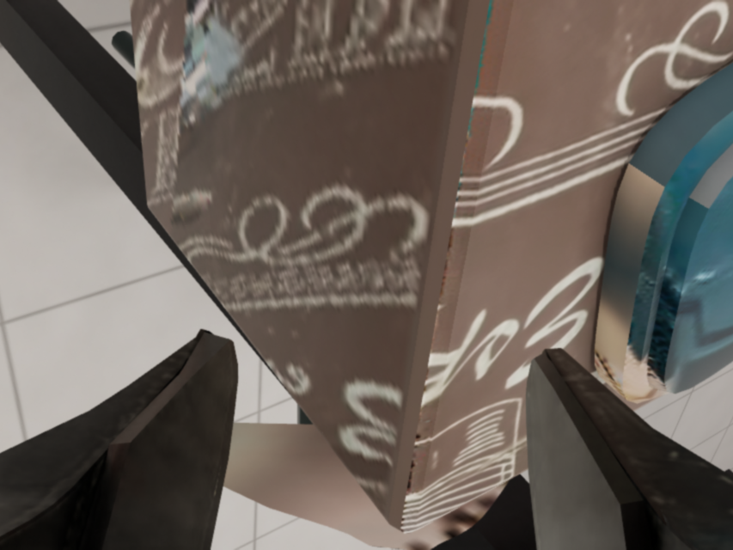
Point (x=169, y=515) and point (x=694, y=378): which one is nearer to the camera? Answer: Point (x=169, y=515)
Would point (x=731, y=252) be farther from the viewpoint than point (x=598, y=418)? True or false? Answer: True
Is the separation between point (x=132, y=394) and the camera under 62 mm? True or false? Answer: False
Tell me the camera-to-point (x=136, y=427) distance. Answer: 99 mm
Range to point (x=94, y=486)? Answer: 92 mm
